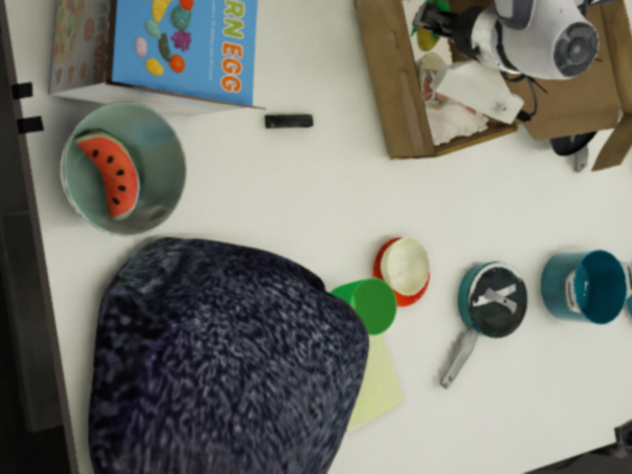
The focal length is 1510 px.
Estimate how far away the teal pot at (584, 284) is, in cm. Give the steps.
Real size: about 11.1 cm
Edges: (587, 250), (587, 323)
Apparent size = 323 - 250 = 73 px
Distance = focal length * real size / apparent size = 1510 * 11.1 / 73 = 229.6 cm
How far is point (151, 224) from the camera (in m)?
1.862
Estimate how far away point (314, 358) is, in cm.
188.8
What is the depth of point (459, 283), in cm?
224.1
